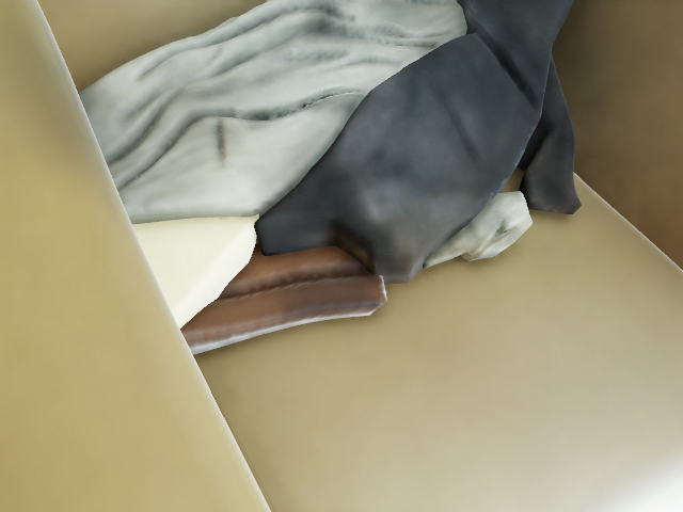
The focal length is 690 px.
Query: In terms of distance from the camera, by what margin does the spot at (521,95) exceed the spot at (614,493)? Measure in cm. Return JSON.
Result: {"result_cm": 8.8}
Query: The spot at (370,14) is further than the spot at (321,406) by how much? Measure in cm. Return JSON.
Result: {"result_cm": 12.6}
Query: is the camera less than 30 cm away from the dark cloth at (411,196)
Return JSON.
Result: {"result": false}
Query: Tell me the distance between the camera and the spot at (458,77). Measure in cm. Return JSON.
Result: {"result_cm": 60.8}
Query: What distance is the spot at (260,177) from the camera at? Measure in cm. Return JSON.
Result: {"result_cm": 53.7}
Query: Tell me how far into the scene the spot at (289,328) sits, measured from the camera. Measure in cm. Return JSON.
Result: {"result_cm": 57.2}
